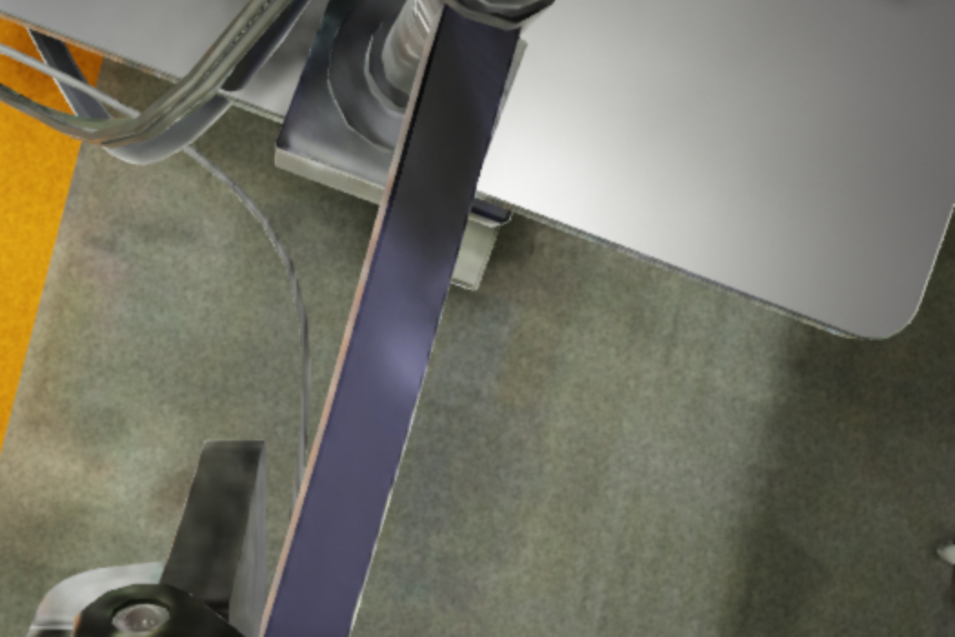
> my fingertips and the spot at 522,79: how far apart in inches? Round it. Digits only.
14
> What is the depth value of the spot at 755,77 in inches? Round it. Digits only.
21
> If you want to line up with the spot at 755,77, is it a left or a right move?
right
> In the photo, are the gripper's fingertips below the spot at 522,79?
yes
